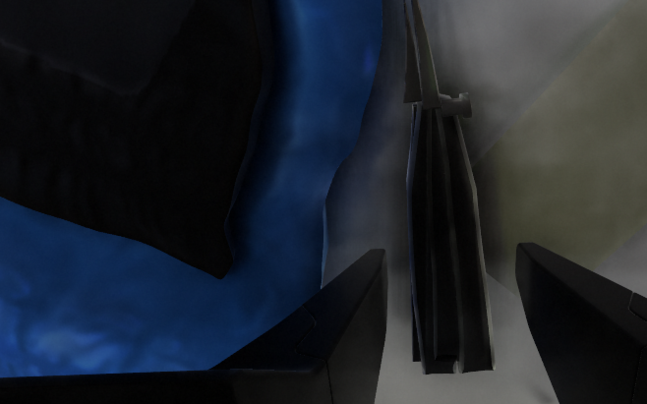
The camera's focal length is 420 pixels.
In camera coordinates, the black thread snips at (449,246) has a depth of 10.5 cm.
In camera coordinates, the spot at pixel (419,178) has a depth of 10.0 cm.
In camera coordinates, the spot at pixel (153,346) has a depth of 13.4 cm.
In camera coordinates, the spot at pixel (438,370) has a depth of 11.9 cm.
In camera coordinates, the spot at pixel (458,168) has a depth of 9.8 cm.
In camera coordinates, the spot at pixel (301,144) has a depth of 11.0 cm.
